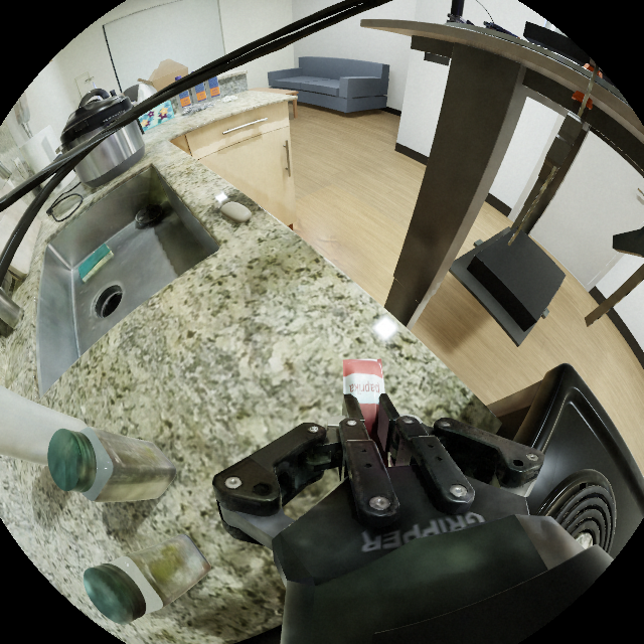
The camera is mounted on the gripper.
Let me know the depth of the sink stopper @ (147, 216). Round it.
23 inches
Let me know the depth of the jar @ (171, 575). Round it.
4 inches
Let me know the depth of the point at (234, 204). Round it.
14 inches
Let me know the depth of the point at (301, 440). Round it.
4 inches
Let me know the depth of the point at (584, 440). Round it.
5 inches
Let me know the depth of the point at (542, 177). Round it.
8 inches
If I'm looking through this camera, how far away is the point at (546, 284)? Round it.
32 inches
